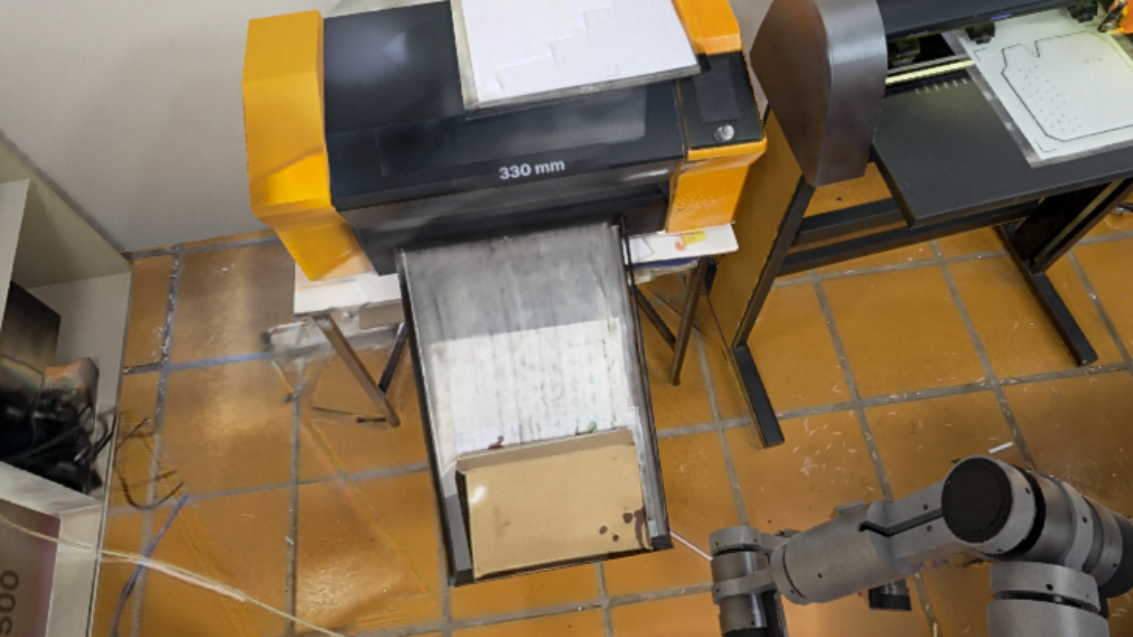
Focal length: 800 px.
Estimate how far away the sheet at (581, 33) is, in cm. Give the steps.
Physical size ≈ 33.5 cm
Edge pixels: (456, 55), (694, 15)
Size in the image = √((694 - 456)² + (55 - 15)²) = 241 px
Depth = focal length × physical size / size in the image = 800 × 33.5 / 241 = 111.2 cm
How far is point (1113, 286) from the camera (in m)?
1.941
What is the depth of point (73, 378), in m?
1.818
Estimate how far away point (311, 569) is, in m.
1.686
